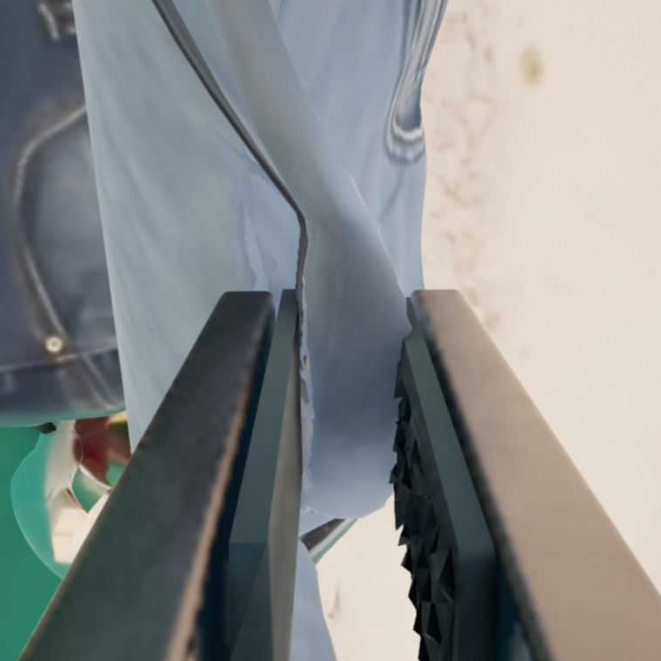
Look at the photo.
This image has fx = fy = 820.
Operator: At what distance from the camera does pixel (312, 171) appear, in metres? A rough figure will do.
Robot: 0.09m.
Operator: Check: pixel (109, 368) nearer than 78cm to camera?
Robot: Yes.
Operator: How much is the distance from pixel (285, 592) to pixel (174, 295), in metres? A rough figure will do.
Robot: 0.07m.
